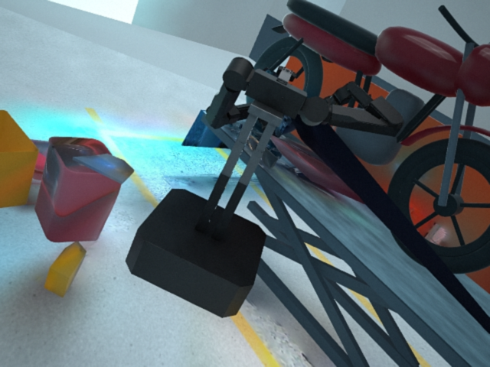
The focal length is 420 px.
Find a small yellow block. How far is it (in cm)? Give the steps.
Pixel: (59, 269)
Edge pixels: (50, 291), (80, 244)
Size in the image = √((80 − 50)² + (291 − 244)²) = 56 px
Real size ≈ 23.3 cm
Depth = focal length × real size ÷ size in the image = 420 × 23.3 ÷ 56 = 174.8 cm
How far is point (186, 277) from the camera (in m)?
1.961
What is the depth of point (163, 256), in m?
1.938
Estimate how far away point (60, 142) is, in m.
2.102
